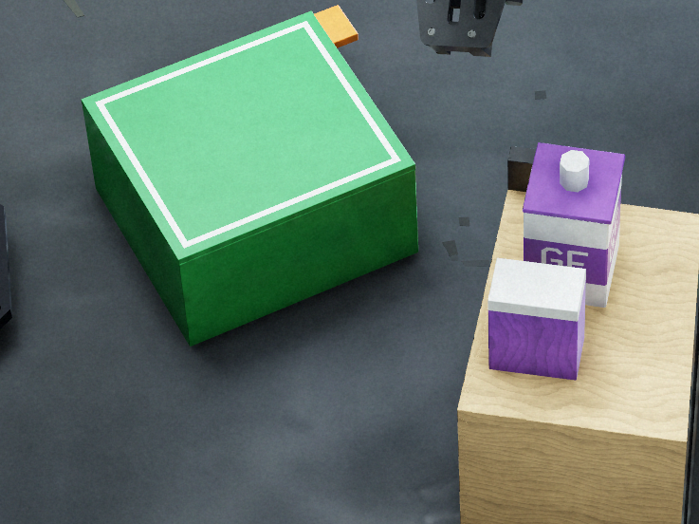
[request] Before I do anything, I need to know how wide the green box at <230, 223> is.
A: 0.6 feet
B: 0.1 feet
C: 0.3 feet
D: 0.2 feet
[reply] A: 0.6 feet
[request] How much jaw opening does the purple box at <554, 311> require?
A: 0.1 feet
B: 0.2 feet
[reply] B: 0.2 feet
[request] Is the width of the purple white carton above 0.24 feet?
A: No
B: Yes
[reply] A: No
